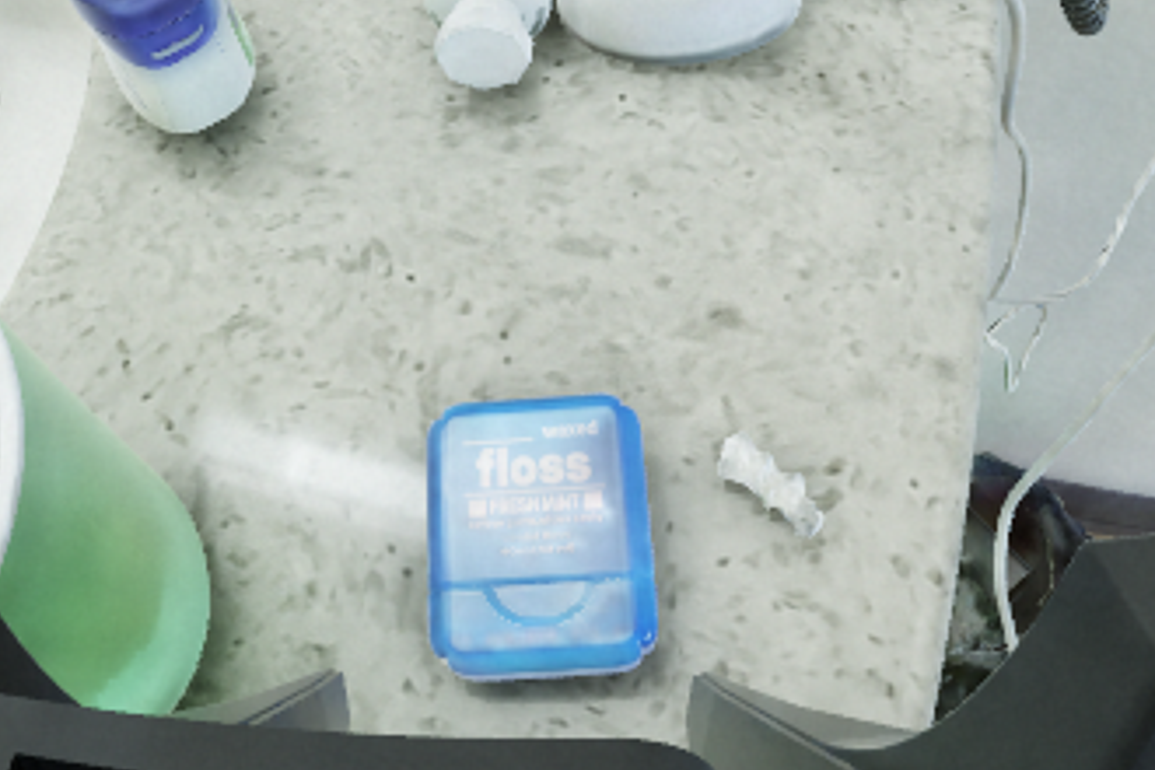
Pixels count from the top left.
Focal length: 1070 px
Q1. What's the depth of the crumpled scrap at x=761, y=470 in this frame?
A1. 19.7 cm

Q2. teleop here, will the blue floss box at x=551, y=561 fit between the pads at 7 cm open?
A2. yes

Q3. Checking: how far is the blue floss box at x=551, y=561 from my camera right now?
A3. 18.2 cm

